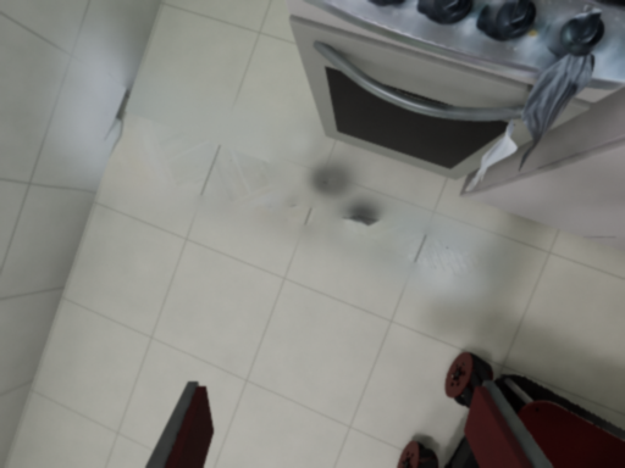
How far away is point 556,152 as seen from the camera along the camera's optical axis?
0.657 metres

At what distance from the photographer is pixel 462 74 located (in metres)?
0.530

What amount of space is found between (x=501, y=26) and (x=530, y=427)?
100.9 centimetres

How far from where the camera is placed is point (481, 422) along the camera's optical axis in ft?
0.356

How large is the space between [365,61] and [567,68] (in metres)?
0.307

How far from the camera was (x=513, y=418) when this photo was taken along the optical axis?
0.100 metres

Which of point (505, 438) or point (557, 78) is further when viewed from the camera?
point (557, 78)

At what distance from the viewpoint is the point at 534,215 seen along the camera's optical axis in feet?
3.455

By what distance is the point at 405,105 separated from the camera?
57.6 centimetres

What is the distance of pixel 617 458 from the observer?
887mm

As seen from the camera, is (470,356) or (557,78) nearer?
(557,78)

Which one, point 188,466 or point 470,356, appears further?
point 470,356

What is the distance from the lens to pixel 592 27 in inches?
15.06

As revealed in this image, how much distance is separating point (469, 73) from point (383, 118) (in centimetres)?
32.2

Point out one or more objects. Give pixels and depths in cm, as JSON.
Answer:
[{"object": "cloth", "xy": [558, 83], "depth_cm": 42.8}, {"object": "oven door", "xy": [382, 105], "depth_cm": 75.7}, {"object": "stove knob", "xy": [571, 33], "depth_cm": 39.7}, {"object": "cabinet door", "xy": [593, 196], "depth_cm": 71.2}]

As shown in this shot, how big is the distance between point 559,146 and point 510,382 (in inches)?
30.86

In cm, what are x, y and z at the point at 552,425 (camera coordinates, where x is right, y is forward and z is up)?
(65.9, 90.8, -52.8)

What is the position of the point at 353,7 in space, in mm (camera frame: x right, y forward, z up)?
(56, 451, 309)
